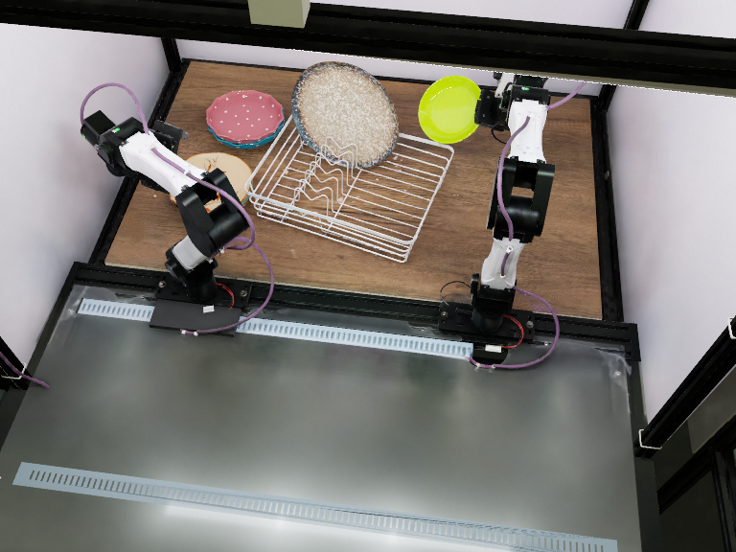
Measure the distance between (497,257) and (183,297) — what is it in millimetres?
679

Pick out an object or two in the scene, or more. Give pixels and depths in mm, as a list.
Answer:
- white wire dish rack (308, 212): 1550 mm
- pink polka dot plate (224, 119): 1839 mm
- small lime green plate (459, 94): 1587 mm

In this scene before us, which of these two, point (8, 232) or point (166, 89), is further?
point (166, 89)

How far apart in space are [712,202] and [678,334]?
0.802ft

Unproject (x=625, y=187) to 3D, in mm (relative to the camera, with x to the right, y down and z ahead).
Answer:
(620, -213, 1729)

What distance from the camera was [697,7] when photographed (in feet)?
4.518

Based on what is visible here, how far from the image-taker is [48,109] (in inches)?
56.44

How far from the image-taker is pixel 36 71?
1378 mm

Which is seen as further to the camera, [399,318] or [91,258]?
[91,258]

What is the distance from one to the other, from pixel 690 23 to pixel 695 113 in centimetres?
21.1

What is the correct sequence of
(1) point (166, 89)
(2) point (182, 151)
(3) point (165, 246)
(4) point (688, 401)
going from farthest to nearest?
(1) point (166, 89) → (2) point (182, 151) → (3) point (165, 246) → (4) point (688, 401)

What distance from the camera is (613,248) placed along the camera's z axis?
1.700 m

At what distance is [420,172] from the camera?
1.776 m

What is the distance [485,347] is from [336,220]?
16.30 inches

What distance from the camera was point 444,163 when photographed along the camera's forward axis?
1795 mm

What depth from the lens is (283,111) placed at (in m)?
1.859

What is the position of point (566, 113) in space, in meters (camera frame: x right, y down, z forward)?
(0.526, -0.430, 1.900)

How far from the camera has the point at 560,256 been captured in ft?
5.347
